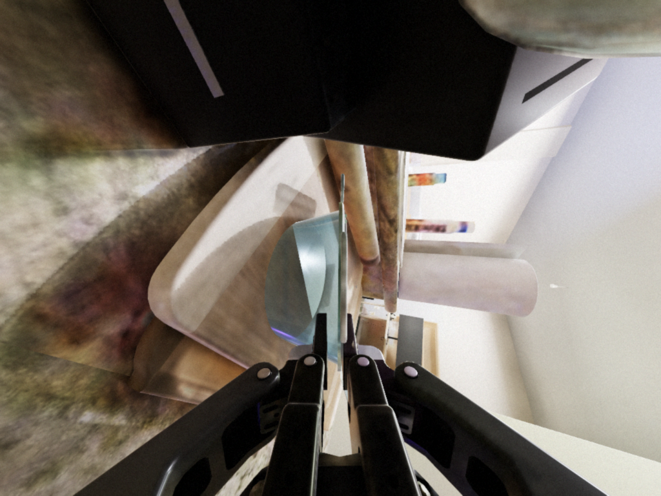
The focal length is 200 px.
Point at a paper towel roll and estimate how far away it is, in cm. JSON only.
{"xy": [443, 272], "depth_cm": 48.1}
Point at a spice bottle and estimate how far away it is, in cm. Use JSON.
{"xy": [433, 179], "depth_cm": 60.5}
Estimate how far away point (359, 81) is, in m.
0.091
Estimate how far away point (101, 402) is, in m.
0.097
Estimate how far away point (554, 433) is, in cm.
110.9
